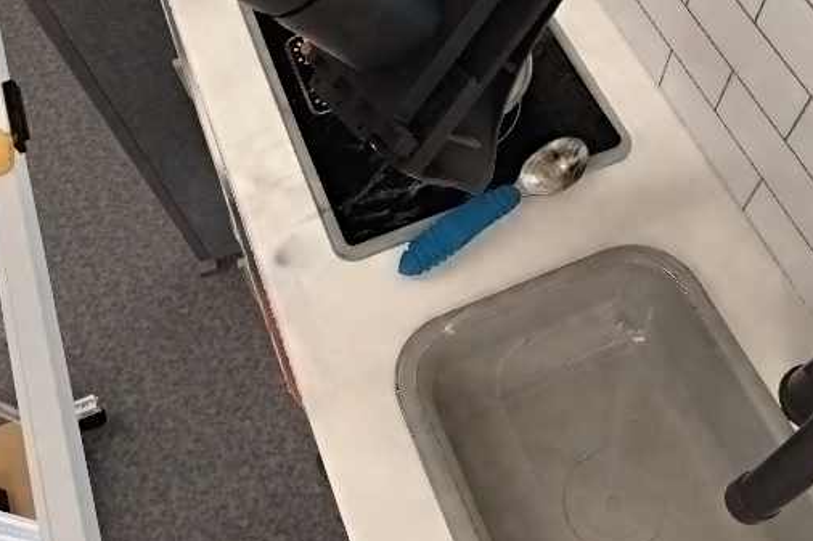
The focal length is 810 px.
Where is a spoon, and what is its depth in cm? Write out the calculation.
Location: (545, 172)
Opposite edges: (402, 274), (587, 145)
Size in pixels = √((587 − 402)² + (274 − 145)²) = 226 px
Actual size ≈ 13.3 cm
Distance from the camera = focal length × actual size / size in pixels = 810 × 13.3 / 226 = 47.7 cm
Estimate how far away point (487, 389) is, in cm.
49.2
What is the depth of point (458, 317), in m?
0.439
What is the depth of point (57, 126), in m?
1.347
